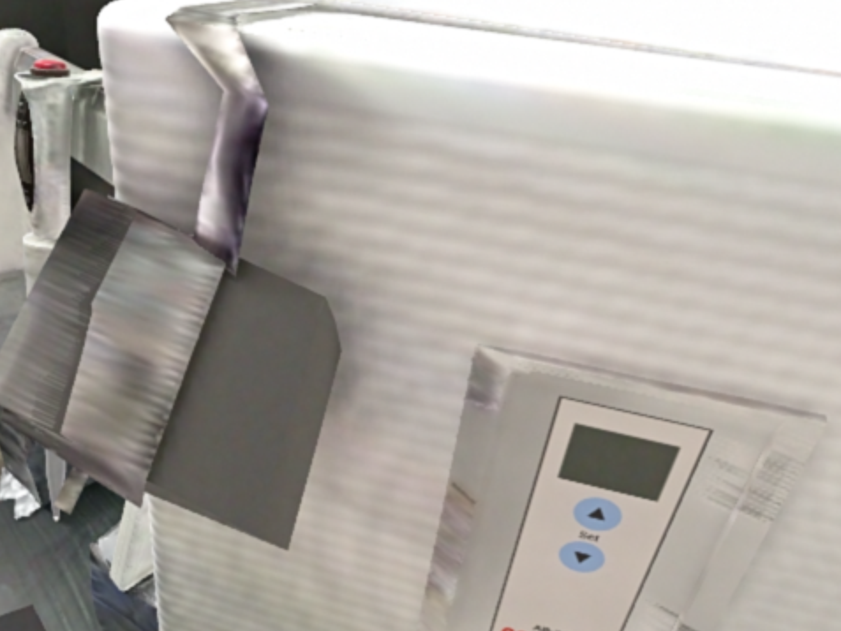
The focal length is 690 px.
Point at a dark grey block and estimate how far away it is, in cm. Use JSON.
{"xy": [244, 356], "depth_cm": 16.3}
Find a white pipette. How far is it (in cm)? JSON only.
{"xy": [44, 110], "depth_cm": 42.0}
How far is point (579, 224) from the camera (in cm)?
17.5
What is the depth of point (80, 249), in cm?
16.9
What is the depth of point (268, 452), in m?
0.154
